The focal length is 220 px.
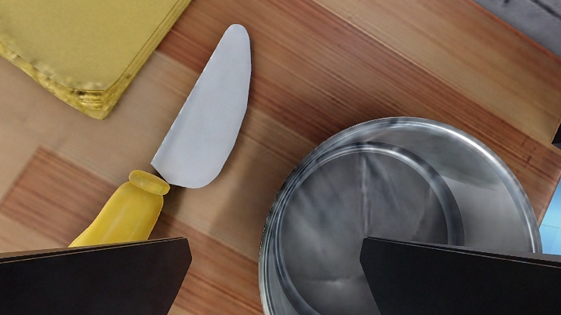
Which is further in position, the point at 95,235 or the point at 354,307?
the point at 354,307

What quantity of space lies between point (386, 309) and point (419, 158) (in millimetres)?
68

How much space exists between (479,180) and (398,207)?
0.032 m

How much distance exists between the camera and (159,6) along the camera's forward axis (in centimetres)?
9.6

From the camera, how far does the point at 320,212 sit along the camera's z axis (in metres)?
0.100

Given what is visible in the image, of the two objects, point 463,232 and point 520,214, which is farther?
point 463,232

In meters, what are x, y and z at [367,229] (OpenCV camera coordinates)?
(0.040, 0.033, 0.101)

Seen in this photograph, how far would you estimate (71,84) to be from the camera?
0.091 meters

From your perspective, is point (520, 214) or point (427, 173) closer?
point (520, 214)

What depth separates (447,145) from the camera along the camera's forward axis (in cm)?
8.3

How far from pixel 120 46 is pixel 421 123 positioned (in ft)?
0.405

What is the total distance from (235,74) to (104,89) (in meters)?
0.054

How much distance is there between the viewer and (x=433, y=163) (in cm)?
9.9

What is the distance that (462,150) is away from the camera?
0.267 feet

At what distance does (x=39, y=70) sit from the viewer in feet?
0.300

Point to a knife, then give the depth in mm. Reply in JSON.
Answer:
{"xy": [228, 70], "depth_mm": 96}

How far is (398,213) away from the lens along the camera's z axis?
0.337 feet

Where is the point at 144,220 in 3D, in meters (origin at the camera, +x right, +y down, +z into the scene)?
(-0.050, 0.024, 0.082)
